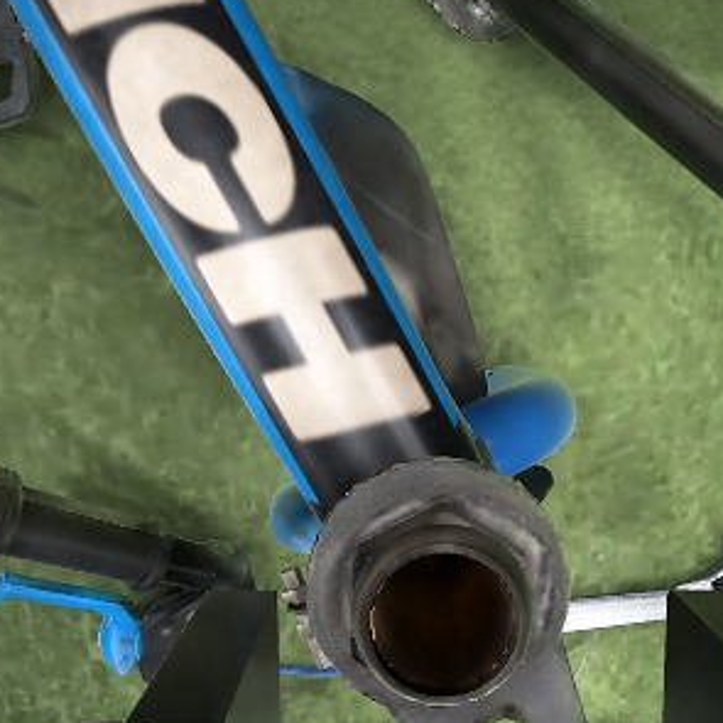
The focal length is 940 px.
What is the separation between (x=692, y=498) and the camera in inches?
20.79

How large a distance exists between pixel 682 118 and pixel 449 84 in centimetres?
15.1

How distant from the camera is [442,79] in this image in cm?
47.5

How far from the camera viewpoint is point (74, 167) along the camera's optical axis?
0.473 meters

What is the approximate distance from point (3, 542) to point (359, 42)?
0.928ft

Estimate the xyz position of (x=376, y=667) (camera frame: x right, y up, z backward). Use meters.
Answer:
(0.002, -0.048, -0.143)

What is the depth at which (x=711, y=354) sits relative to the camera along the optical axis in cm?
51.1

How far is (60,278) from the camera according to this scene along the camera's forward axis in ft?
1.586

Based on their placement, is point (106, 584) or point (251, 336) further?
point (106, 584)

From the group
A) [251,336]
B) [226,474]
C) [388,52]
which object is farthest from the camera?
[226,474]

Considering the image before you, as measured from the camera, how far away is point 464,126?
1.575 ft

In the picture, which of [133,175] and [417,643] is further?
[133,175]

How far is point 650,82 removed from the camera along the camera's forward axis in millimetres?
366

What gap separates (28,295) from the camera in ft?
1.588

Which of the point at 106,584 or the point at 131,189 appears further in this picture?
the point at 106,584

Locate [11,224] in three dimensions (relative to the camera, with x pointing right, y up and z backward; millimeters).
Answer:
(-172, 67, -477)

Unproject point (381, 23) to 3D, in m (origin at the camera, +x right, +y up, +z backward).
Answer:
(0.010, 0.162, -0.468)

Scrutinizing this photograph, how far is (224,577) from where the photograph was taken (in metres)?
0.469

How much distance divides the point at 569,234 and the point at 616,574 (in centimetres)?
19.8

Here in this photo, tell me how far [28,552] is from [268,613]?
1.120 feet

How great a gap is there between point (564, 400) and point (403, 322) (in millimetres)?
164

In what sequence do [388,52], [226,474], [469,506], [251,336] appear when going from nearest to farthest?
[469,506] → [251,336] → [388,52] → [226,474]

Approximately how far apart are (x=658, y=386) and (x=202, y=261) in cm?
38.5
